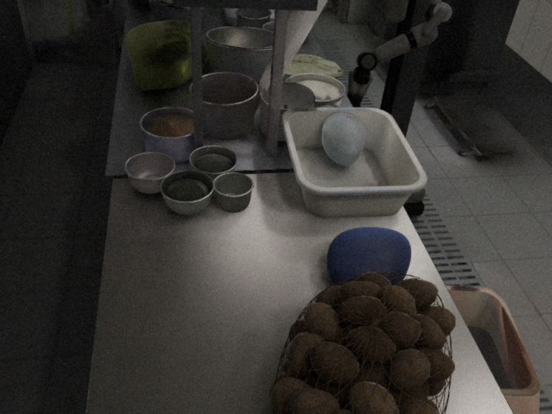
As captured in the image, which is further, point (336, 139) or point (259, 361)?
point (336, 139)

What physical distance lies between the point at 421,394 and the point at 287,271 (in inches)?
14.86

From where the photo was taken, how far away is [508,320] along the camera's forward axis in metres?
1.30

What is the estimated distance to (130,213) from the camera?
117.2 cm

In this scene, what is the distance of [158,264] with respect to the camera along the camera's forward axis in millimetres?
1059

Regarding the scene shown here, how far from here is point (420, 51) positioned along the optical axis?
2.20m

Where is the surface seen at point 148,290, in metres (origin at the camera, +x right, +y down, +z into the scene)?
(-0.235, 0.153, 1.008)

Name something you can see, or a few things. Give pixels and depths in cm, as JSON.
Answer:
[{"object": "white basin", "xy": [350, 176], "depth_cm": 132.6}, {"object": "large metal bowl", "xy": [258, 34], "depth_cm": 177.8}]

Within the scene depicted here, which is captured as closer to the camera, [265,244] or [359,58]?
[265,244]

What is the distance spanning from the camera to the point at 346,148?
1.27m

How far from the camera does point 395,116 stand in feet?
7.82

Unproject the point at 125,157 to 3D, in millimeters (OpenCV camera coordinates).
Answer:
(-366, -121, 1331)

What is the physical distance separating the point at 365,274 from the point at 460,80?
2.92 m

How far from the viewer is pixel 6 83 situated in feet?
9.61

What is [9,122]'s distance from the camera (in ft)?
9.71

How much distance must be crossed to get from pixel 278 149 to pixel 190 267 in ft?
1.52

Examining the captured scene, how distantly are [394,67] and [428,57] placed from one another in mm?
1232

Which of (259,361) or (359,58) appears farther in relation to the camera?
(359,58)
